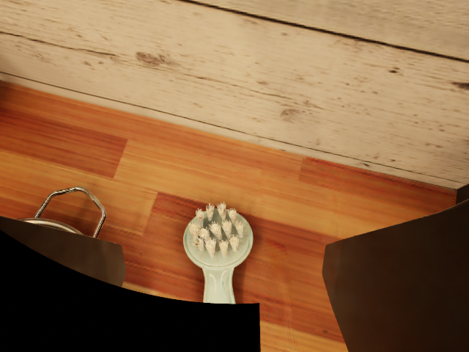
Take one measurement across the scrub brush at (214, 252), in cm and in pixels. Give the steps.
Actual size: about 3.6 cm
Edges: (186, 252), (249, 252)
Size in pixels = 249 - 186 = 63 px
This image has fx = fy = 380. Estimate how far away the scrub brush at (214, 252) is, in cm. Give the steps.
Depth = focal length * actual size / size in pixels = 380 * 3.6 / 63 = 21.7 cm
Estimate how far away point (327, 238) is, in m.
0.233
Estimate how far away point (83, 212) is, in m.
0.237
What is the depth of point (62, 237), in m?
0.077
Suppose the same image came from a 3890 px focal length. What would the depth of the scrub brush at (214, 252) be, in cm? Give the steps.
Depth = focal length * actual size / size in pixels = 3890 * 3.6 / 63 = 222.3 cm
